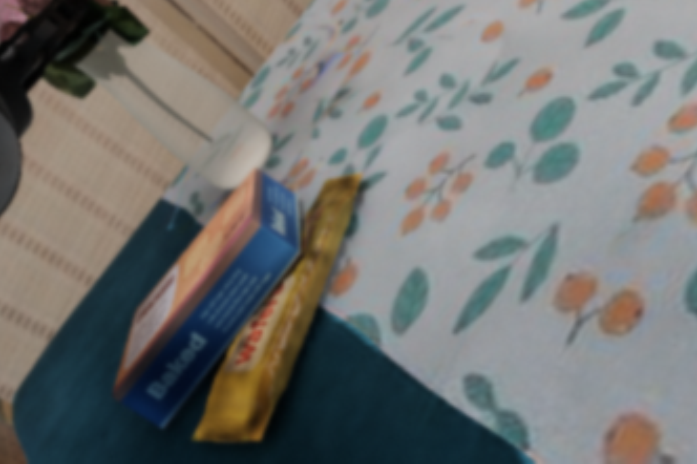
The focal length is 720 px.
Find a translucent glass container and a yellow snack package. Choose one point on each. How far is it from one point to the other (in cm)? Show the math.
Translucent glass container: at (213, 124), depth ≈ 67.7 cm
Yellow snack package: at (261, 372), depth ≈ 47.3 cm
Gap in the image plane ≈ 18.7 cm
Depth gap = 67.7 - 47.3 = 20.4 cm
Total distance = sqrt(gap in the image plane^2 + depth gap^2) = sqrt(18.7^2 + 20.4^2) = 27.7 cm
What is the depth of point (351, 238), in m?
0.530
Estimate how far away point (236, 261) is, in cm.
52.7
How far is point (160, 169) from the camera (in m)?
1.076
